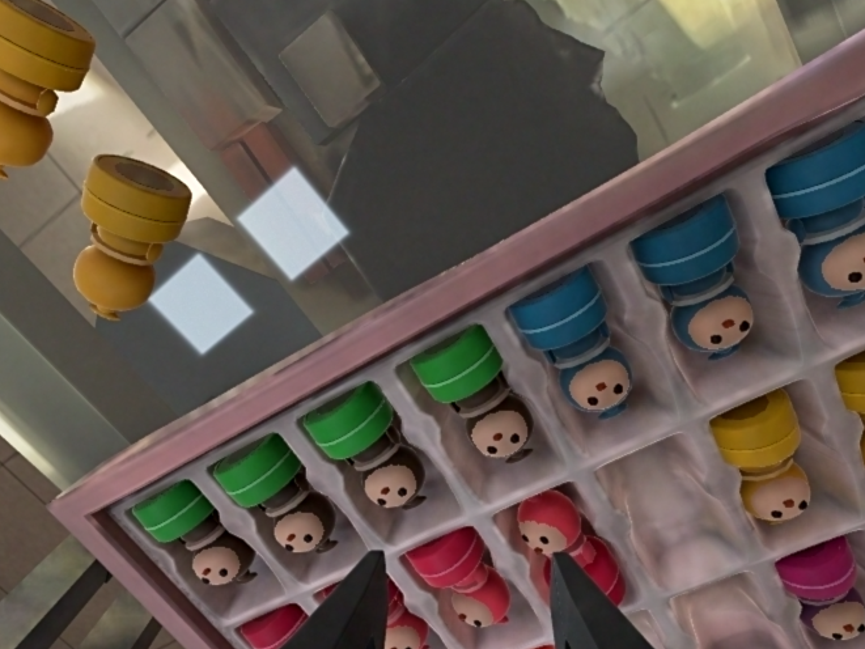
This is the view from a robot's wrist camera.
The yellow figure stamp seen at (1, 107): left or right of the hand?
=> left
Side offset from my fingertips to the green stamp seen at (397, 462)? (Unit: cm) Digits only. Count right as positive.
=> -2.0
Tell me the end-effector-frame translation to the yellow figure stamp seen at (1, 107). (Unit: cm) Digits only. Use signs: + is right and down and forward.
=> (-10.9, -9.0, 4.2)
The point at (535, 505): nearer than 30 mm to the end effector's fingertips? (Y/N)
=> N.
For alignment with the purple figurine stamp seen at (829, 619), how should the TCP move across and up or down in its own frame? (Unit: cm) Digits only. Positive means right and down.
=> (10.8, 4.9)
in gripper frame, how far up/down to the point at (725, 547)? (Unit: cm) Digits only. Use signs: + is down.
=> 3.1
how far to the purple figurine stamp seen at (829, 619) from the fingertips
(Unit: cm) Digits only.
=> 12.5
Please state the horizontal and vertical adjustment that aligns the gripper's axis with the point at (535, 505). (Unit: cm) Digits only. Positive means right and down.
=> (2.0, 1.7)
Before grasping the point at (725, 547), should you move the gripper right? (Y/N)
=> Y.
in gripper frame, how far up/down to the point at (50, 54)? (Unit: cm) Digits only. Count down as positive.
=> -10.1
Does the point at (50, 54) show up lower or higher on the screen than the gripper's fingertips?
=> Higher.
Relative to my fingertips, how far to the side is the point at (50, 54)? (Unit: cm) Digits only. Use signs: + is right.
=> -9.3
